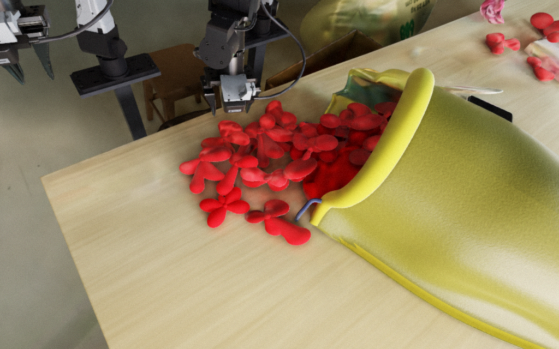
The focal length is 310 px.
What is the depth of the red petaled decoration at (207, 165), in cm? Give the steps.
Real span ≈ 7.7 cm
Endpoints: (199, 152), (216, 180)
Span in the image = √((216 - 199)² + (180 - 152)²) = 33 px
Distance = focal length × real span / span in the image = 310 × 7.7 / 33 = 72.3 cm
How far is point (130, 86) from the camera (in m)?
0.86
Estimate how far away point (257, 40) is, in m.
0.99
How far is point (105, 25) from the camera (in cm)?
67.7
